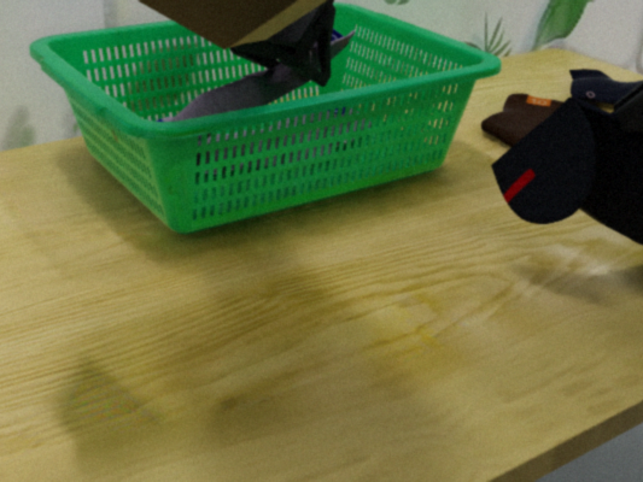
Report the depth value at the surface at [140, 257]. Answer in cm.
66.2 cm from the camera.
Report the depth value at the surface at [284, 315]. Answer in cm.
59.5 cm from the camera.
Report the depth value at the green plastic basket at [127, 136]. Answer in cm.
67.1 cm from the camera.
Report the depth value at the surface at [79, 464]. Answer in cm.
46.1 cm from the camera.
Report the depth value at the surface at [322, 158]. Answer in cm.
72.0 cm from the camera.
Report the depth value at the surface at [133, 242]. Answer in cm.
68.2 cm from the camera.
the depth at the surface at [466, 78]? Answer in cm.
Maybe 73.4 cm.
